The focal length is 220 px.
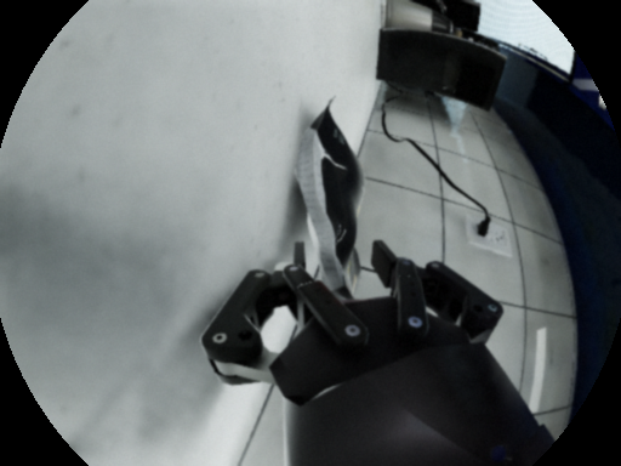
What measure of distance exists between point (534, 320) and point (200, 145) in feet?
1.709

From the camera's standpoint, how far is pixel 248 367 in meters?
0.069

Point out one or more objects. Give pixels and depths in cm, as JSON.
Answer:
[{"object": "socket", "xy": [490, 242], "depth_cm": 32.9}, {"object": "black chip bag", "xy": [342, 183], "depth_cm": 14.4}]

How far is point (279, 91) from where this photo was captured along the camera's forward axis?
0.318ft

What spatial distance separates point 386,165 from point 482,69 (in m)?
0.420

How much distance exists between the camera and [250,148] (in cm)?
9.1

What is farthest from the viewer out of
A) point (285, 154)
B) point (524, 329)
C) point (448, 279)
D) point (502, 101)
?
point (502, 101)

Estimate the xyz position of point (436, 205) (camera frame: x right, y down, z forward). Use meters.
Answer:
(0.252, -0.055, 0.394)

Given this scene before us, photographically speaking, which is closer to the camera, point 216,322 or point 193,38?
point 193,38

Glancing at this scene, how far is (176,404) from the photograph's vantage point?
0.069 metres

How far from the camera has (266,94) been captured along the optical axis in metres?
0.087

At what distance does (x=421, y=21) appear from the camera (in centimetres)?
34.2

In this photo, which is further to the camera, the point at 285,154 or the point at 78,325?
the point at 285,154

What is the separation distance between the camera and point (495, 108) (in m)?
0.732

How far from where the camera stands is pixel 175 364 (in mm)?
69

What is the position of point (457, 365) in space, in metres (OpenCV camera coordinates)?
(0.033, 0.029, 0.035)

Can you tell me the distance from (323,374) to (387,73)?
0.685 meters

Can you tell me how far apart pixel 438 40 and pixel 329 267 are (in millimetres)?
638
